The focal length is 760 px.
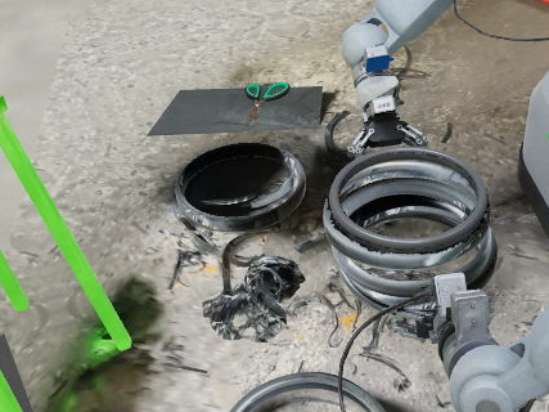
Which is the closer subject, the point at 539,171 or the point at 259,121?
the point at 539,171

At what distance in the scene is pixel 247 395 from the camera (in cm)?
113.0

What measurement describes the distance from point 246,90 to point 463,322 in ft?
3.45

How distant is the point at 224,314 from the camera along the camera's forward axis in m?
1.30

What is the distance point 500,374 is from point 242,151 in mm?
916

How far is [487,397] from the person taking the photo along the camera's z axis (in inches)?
32.45

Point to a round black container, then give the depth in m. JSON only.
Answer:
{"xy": [286, 211], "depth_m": 1.469}

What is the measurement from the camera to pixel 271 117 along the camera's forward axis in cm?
175.2

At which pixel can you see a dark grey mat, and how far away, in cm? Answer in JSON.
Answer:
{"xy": [230, 102], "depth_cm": 181.9}

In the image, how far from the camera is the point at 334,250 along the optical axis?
1227 mm

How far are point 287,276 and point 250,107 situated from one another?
57.6 centimetres

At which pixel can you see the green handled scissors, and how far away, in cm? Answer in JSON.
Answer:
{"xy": [256, 98], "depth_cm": 180.4}

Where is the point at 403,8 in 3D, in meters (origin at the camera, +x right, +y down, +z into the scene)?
(0.240, -0.368, 1.418)

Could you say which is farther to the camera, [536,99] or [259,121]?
[259,121]

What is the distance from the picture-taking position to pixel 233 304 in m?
1.30

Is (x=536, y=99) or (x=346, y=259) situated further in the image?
(x=536, y=99)

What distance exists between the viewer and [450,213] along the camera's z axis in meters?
1.35

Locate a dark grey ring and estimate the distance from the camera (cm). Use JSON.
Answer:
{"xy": [377, 243], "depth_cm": 114.3}

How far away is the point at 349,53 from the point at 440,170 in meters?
0.32

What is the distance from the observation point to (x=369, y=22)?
4.862 feet

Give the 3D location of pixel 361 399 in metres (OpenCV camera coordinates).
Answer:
(0.128, 0.284, 1.115)
